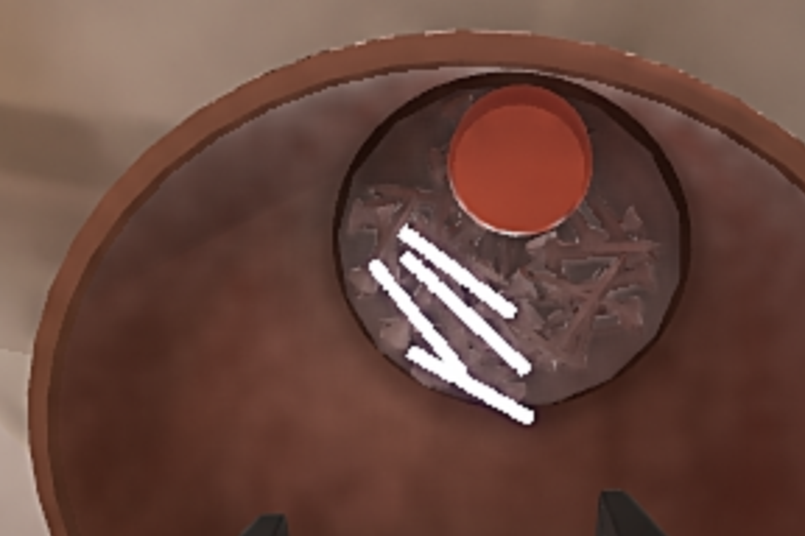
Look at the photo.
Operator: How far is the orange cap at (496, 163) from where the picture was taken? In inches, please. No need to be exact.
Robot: About 7 in.
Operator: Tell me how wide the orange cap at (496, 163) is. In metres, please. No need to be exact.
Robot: 0.03 m
